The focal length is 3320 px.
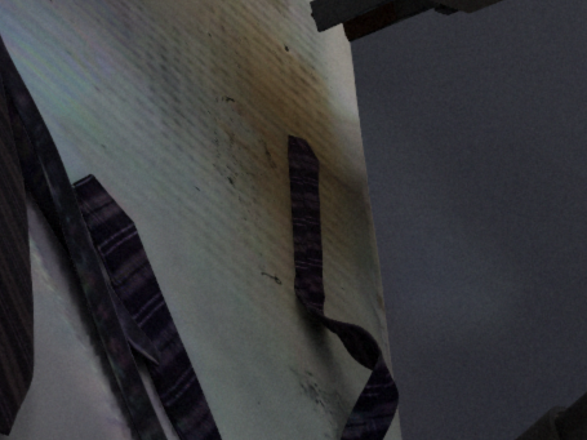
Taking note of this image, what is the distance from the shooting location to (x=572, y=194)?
4593mm

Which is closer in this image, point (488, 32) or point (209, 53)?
point (209, 53)

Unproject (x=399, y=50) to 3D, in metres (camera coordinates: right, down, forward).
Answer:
(0.143, -0.229, 4.491)

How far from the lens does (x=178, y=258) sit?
2.767 meters

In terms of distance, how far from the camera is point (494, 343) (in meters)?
4.696

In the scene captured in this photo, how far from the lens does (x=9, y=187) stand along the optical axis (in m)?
2.484

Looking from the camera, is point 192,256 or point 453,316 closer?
point 192,256

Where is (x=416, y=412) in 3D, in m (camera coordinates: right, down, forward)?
(0.175, 0.275, 4.743)

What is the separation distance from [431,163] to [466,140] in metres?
0.059

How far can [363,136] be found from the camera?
4.547 meters

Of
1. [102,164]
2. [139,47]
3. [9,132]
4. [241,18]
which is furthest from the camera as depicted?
[241,18]

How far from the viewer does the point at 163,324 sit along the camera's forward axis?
8.627 ft

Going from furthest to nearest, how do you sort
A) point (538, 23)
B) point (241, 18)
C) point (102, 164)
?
point (538, 23) → point (241, 18) → point (102, 164)

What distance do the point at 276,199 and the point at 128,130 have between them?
22.2 cm

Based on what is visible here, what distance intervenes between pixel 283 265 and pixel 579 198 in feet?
5.569

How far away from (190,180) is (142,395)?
0.463 meters

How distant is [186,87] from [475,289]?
162.4cm

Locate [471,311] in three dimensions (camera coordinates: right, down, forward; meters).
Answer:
(0.250, 0.129, 4.672)

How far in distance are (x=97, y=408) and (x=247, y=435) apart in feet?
0.694

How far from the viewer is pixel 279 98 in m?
3.276

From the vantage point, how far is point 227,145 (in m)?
3.062

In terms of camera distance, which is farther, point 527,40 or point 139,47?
point 527,40

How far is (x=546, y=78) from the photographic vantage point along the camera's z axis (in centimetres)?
451.4
